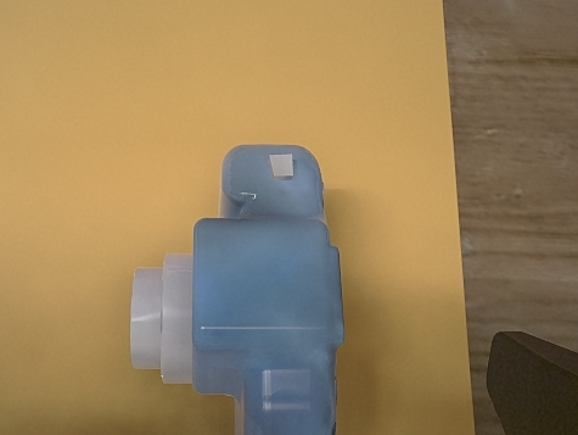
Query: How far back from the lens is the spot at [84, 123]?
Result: 22.2cm.
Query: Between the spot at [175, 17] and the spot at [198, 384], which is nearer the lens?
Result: The spot at [198, 384].
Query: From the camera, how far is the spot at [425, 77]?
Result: 25.0cm.
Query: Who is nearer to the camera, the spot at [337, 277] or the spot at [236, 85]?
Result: The spot at [337, 277].
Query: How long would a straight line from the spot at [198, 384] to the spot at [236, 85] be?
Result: 11.7cm.
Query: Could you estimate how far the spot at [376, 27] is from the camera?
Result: 25.5cm.
